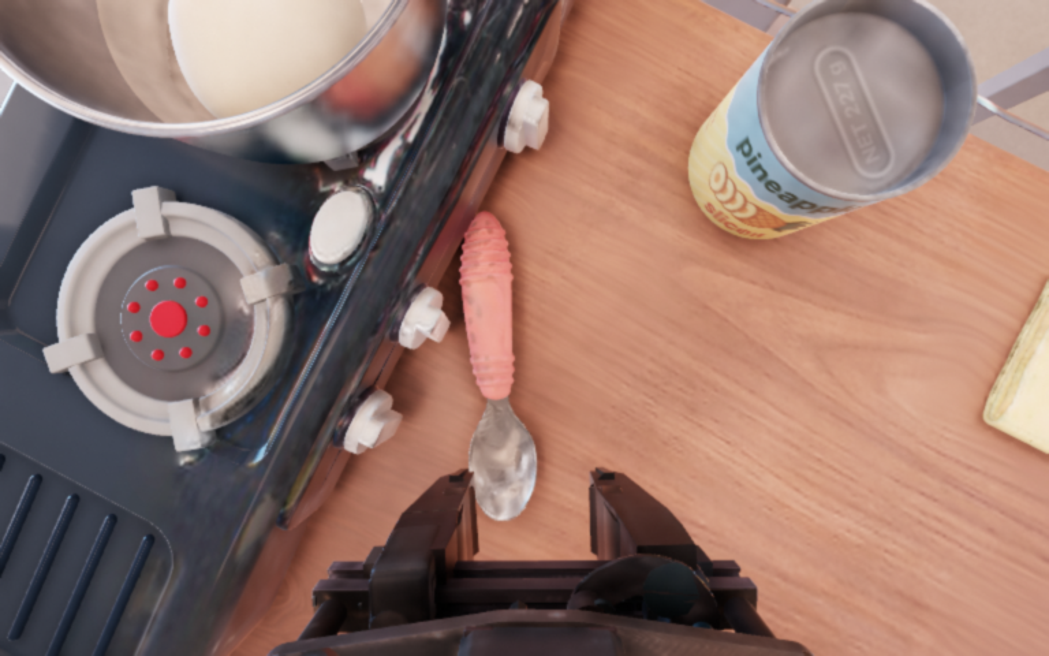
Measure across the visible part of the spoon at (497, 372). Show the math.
True size ≈ 13.5 cm
Edge pixels: (489, 211), (505, 520)
Size in pixels = √((505 - 489)² + (520 - 211)²) = 309 px
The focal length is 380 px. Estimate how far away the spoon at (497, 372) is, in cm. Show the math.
Depth = focal length · true size / size in pixels = 380 · 13.5 / 309 = 16.6 cm
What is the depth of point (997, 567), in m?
0.172
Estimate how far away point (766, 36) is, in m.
0.173
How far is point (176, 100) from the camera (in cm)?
12.3
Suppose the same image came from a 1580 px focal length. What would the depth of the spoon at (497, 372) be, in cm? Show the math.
Depth = focal length · true size / size in pixels = 1580 · 13.5 / 309 = 69.0 cm
